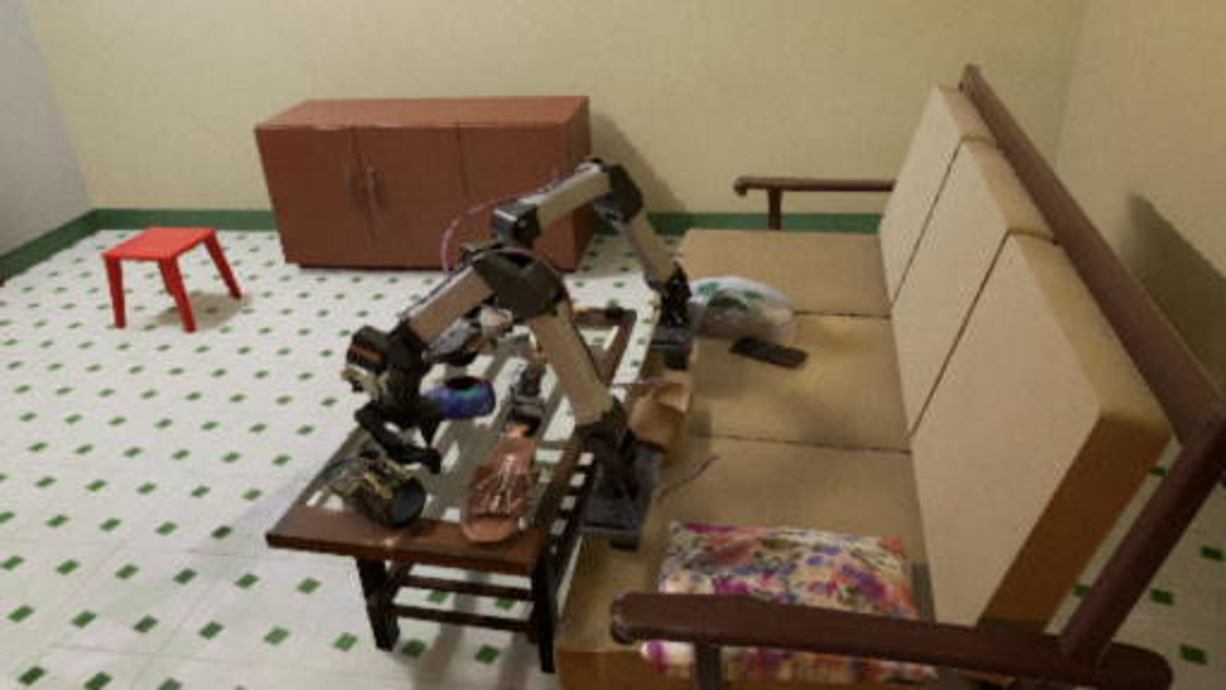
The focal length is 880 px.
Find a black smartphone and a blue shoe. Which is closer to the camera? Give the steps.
Black smartphone: at (769, 350), depth: about 208.3 cm
Blue shoe: at (458, 398), depth: about 168.9 cm
Depths: 168.9 < 208.3
Closer: blue shoe
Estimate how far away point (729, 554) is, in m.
1.37
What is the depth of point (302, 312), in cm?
323.6
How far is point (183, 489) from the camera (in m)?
2.29
